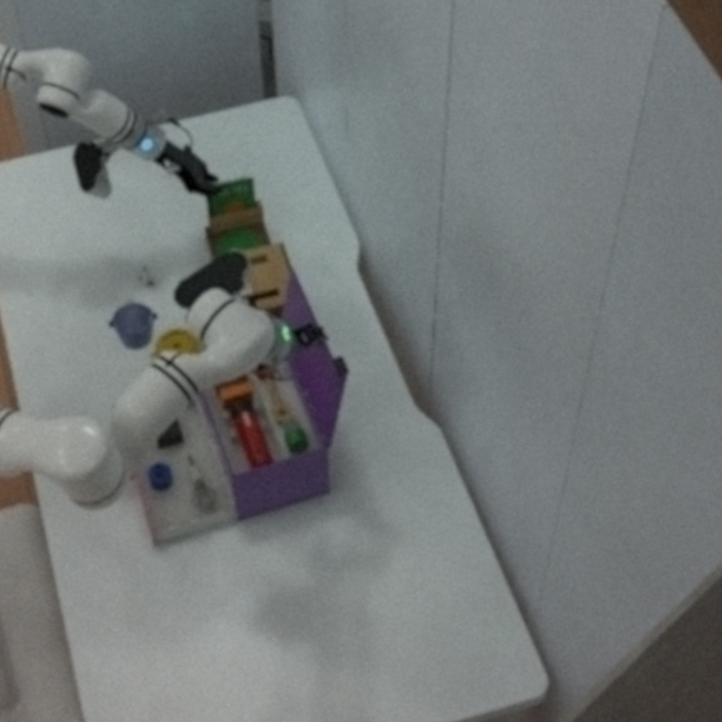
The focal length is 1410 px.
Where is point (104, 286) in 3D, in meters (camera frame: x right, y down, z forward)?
(-0.419, -0.121, 2.284)

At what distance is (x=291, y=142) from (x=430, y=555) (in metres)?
0.84

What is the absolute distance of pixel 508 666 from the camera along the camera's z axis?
1.90 m

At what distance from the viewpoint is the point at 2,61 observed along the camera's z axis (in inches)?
76.27

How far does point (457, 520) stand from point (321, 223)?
23.77 inches

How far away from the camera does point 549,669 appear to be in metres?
1.93

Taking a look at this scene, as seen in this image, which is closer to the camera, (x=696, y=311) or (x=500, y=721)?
(x=696, y=311)

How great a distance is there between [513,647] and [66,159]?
1167mm

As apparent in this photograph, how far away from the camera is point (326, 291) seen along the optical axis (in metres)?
2.28

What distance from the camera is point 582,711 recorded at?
75.3 cm

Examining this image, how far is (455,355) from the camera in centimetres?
196.1

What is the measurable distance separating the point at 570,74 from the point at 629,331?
0.800 feet

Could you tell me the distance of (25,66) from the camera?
6.389 ft

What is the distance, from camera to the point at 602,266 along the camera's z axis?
1353 mm

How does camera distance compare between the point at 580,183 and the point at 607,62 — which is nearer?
the point at 607,62

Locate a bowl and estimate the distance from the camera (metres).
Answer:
(127,323), 2.224 metres

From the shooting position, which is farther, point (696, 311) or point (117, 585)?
point (117, 585)

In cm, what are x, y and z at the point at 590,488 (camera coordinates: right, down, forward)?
(24.9, 13.8, 155.7)
